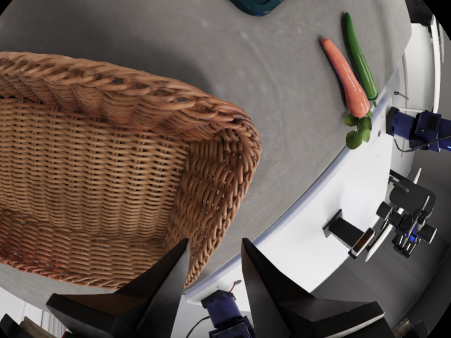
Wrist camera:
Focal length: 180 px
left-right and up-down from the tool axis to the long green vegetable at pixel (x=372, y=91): right 0.27 metres, up 0.14 metres
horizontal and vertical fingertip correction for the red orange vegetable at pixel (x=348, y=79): right 0.18 metres, up 0.14 metres
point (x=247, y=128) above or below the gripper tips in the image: above
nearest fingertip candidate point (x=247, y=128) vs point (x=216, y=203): point (x=216, y=203)
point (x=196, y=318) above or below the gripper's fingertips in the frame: below
